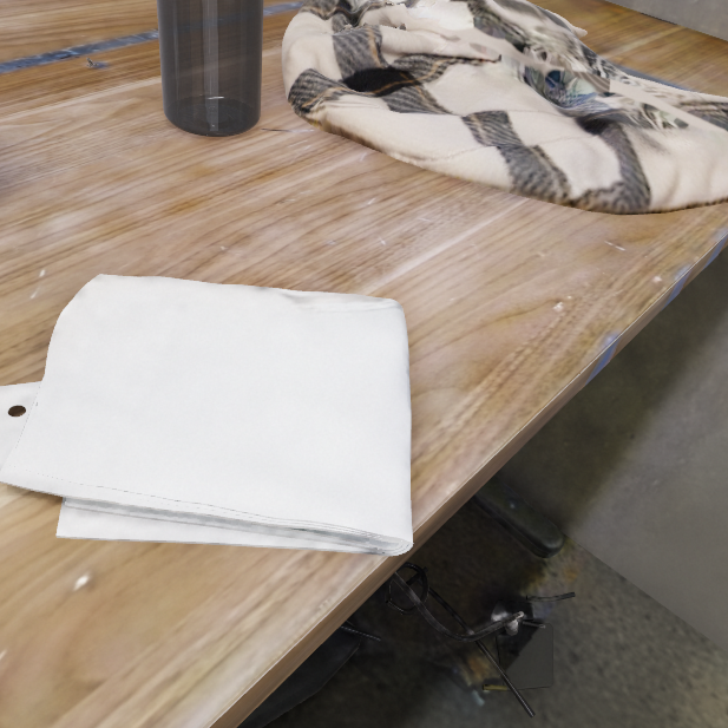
- what is distance of the white folded cloth at (249, 448) to the camera
I need it in cm. Digits only.
= 26.1
- Estimate the distance between the camera and the surface at (522, 0). I need it in cm. Digits only.
= 66.2
- Is the beige checked scarf at (523, 99) at a shallower depth than the surface at (340, 601)? (Y/N)
= N
- how far away is the dark grey bottle at (198, 57) from the camera in this shot
I need it in cm. Digits only.
= 43.0
- How far is the dark grey bottle at (198, 57) located from the white folded cloth at (249, 448)? I need it in cm. Digits only.
= 28.8
